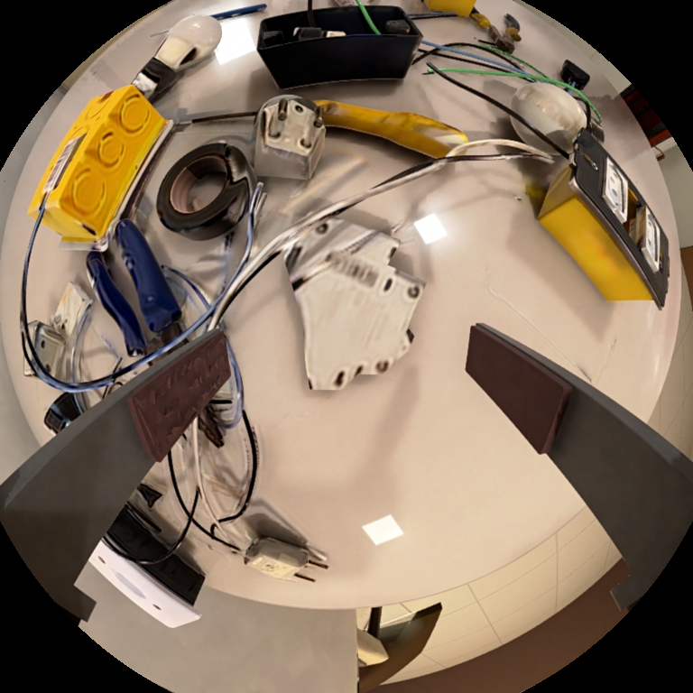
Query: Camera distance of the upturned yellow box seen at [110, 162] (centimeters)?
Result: 9.6
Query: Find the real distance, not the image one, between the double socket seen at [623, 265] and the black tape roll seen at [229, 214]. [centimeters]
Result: 24.3
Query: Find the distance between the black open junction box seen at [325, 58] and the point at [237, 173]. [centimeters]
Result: 10.7
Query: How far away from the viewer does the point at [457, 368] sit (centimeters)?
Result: 14.4
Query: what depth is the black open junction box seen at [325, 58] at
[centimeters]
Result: 10.2
